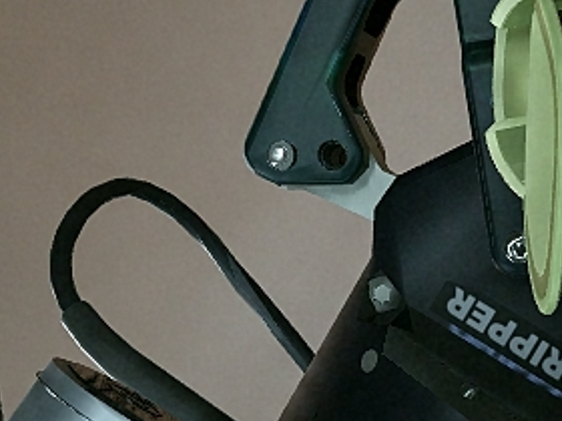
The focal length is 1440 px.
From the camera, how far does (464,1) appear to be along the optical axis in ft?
0.883

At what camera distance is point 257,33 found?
500 millimetres

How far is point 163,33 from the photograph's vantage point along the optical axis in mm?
518

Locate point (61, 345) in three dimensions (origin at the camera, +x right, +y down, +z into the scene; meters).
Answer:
(-0.089, 0.055, 0.605)

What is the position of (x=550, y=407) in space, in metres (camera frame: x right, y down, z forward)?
(0.051, 0.037, 0.267)

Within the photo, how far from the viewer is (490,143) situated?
0.215 metres

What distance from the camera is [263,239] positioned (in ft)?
1.756

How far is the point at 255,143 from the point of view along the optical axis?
11.04 inches

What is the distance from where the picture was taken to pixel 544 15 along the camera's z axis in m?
0.180

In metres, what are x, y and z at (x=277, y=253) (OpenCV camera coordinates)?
(-0.001, 0.016, 0.535)

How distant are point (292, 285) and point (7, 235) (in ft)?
0.415

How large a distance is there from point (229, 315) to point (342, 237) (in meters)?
0.064

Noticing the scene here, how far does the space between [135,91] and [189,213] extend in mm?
162

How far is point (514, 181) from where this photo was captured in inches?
8.40

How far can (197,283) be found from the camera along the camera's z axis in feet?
1.832
